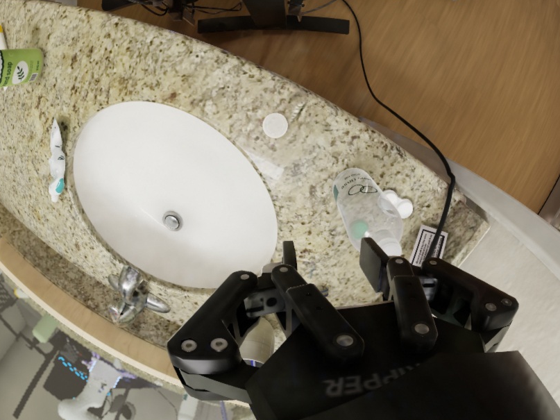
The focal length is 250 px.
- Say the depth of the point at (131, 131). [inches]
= 16.6
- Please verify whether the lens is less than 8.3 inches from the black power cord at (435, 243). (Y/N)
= N
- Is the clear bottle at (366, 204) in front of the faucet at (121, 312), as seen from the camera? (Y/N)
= Y
